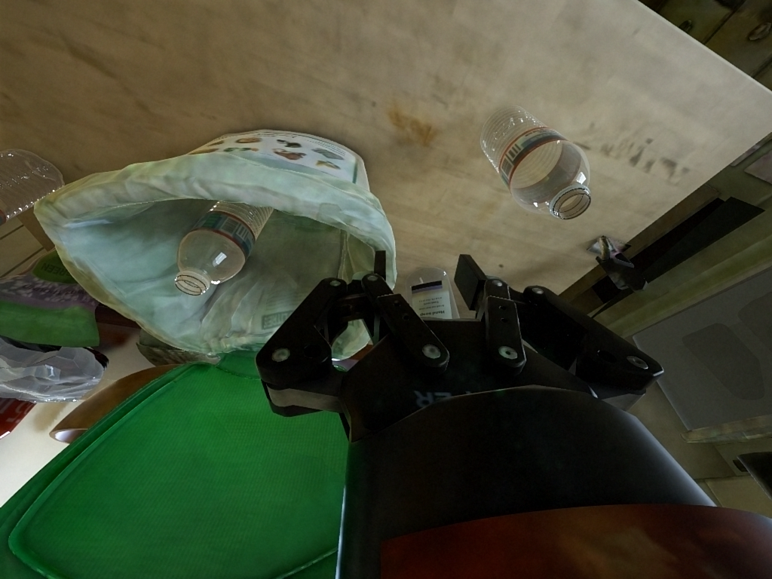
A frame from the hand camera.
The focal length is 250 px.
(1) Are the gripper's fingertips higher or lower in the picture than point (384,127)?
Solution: Lower.
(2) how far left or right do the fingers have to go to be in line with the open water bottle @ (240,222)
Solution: Left 19.6 centimetres.
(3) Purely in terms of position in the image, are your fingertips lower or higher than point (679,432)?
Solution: Higher.
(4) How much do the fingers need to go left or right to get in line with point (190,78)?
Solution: Left 24.4 centimetres.
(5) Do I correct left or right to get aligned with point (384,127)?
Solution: Left.
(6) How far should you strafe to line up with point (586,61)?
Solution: Right 20.7 centimetres.
